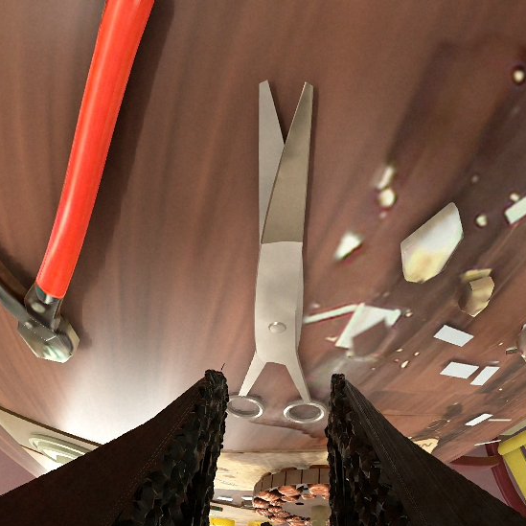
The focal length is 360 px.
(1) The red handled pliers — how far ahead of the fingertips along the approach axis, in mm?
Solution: 11
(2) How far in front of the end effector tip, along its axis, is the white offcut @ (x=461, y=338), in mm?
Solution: 47
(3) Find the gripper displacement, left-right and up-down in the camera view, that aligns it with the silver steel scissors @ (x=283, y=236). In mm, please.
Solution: right by 0; up by 37
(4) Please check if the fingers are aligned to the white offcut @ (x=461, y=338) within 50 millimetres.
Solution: no
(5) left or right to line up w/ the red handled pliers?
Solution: left
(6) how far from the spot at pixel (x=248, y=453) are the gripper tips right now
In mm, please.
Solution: 198
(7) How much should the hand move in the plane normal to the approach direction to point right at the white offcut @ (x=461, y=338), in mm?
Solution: right by 81; down by 15
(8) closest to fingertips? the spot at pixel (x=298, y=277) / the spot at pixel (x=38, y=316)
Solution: spot at pixel (x=298, y=277)
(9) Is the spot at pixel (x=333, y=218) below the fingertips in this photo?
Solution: no
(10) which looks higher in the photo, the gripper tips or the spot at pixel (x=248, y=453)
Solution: the gripper tips
